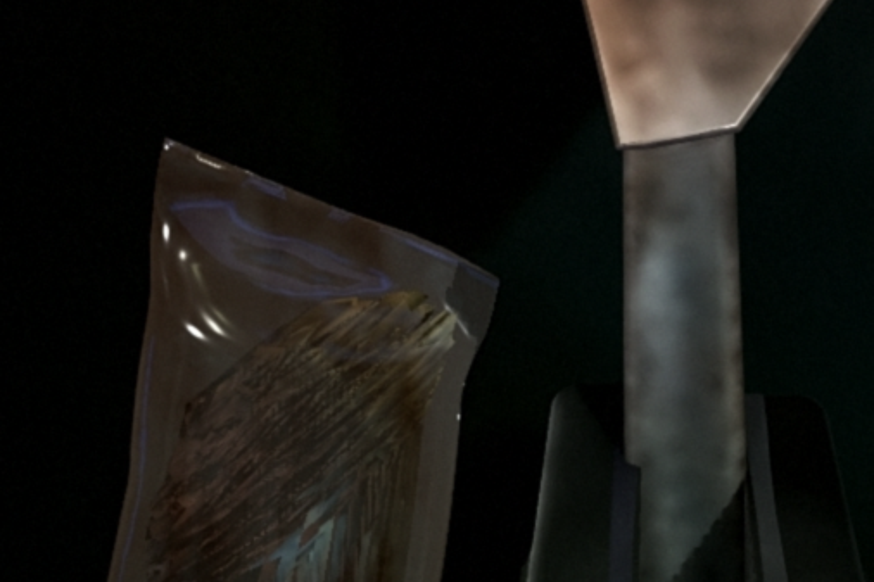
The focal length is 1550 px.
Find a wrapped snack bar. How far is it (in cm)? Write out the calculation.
Position in the image: (263, 487)
Edges: (134, 400), (457, 446)
Size in pixels = √((457 − 134)² + (446 − 400)²) = 326 px
Real size ≈ 3.8 cm
Distance from the camera = focal length × real size ÷ size in pixels = 1550 × 3.8 ÷ 326 = 18.1 cm
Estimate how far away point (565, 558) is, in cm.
8.8
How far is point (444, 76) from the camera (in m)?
0.18
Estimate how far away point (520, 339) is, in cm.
18.9
